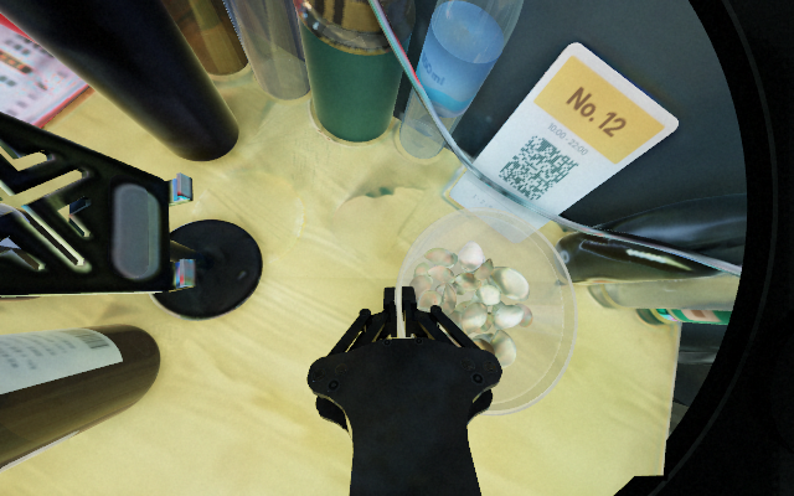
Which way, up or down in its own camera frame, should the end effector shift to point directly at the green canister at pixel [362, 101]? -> Up
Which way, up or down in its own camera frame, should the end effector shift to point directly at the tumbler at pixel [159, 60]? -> Up
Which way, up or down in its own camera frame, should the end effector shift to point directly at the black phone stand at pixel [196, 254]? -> Up
